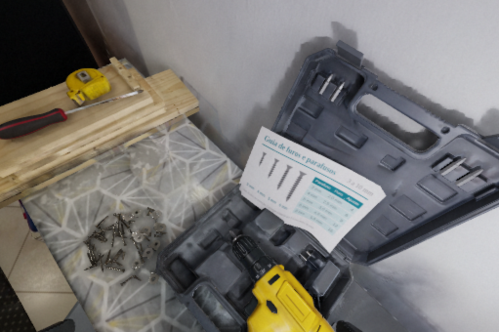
What offset, measured in the gripper's frame, separates the fingertips from the white instruction leaflet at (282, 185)? Round it.
Right 0.08 m, then up 0.03 m, then forward 0.30 m.
To get my fingers lined up with the spot at (74, 238), which way and how far do I move sideways? Round it.
Left 0.29 m.
How far ahead along the tool axis is the yellow cordless drill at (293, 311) from the TCP? Round it.
~0.20 m.
Project the fingertip-to-dark grey tool case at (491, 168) vector onto the approach axis: how long is it? Round it.
~0.15 m.
How far in the gripper's pointing direction does the spot at (377, 251) lie beyond the fingertips? Round it.
~0.26 m.
How far is the spot at (74, 238) from me, looking through this camera? Round it.
~0.37 m.
